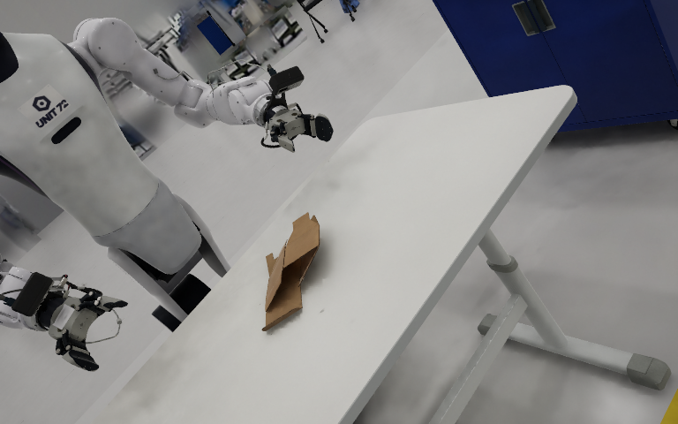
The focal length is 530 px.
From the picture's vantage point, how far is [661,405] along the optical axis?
3.654 ft

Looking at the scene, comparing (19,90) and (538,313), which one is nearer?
(19,90)

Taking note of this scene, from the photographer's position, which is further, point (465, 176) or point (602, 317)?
point (602, 317)

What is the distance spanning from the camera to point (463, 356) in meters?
1.54

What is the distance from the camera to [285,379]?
0.75m

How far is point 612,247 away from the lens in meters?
1.50

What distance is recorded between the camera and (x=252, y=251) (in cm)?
116.9

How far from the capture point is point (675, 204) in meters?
1.48

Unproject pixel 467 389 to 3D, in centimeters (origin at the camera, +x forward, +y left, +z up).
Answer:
(115.3, -28.1, -38.9)

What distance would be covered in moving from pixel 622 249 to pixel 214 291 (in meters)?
1.12

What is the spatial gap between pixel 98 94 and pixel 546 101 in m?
0.95

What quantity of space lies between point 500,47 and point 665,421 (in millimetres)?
1232

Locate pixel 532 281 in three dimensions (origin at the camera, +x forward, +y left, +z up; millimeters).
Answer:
(1595, -586, -209)

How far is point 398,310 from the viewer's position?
709 millimetres

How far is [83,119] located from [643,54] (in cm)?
149.4

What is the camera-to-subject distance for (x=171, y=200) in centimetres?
137.0

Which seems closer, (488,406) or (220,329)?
(220,329)
